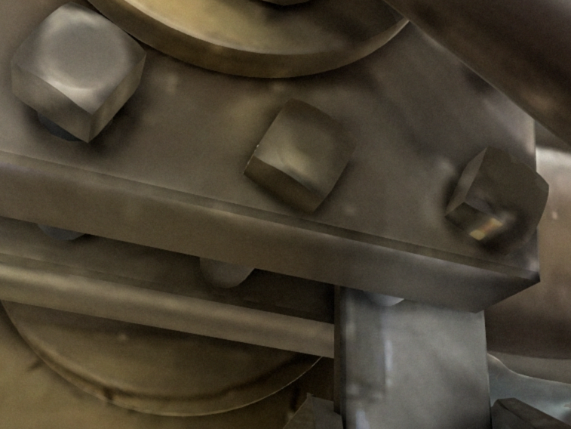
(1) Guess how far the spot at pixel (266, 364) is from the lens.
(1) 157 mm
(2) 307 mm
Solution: 1
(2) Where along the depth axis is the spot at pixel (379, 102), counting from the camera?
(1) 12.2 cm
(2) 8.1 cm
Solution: 2
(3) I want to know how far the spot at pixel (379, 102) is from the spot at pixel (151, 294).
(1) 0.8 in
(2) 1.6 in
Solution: 2
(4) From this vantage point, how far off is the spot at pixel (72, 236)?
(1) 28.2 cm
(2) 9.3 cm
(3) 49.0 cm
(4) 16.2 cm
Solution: 2
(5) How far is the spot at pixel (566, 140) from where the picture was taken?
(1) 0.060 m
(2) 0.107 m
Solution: 1
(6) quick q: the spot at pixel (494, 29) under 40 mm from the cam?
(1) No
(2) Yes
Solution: 1
